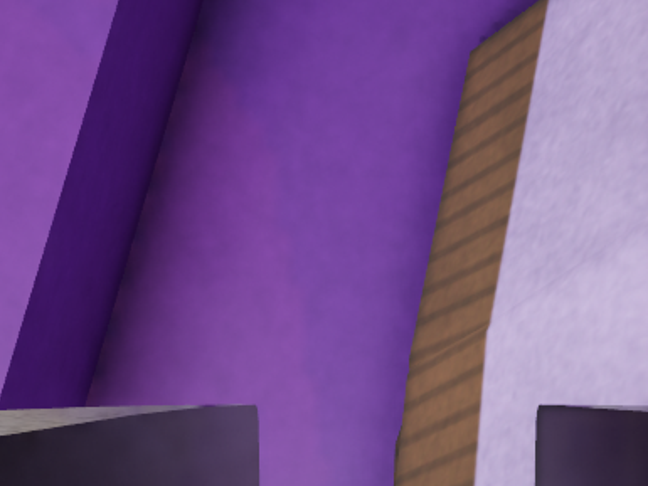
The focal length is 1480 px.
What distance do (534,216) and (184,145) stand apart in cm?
9.1

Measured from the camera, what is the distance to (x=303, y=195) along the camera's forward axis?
317 millimetres

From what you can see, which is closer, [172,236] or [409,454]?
[409,454]

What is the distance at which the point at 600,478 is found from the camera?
10.2 cm

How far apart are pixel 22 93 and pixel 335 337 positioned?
89mm

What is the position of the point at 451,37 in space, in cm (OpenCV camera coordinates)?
(2.8, -4.4, 32.0)

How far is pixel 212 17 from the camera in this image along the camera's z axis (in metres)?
0.324

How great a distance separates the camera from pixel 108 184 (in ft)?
0.937

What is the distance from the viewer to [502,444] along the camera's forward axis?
24.4 cm

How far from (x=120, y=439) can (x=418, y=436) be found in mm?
201

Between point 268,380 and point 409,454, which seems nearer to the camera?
point 409,454

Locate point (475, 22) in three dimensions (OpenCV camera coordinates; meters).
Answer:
(0.033, -0.048, 0.320)

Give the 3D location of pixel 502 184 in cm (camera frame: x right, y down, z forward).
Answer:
(3.4, -1.1, 27.8)

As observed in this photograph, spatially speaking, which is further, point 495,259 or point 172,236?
point 172,236

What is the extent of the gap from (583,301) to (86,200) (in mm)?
95

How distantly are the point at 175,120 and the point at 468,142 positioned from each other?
6.5 centimetres

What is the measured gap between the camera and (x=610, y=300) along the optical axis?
0.738 feet

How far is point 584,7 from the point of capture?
10.65 inches

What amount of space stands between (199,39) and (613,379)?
0.466ft

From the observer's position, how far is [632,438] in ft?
0.302

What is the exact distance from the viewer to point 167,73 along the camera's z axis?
0.309 meters
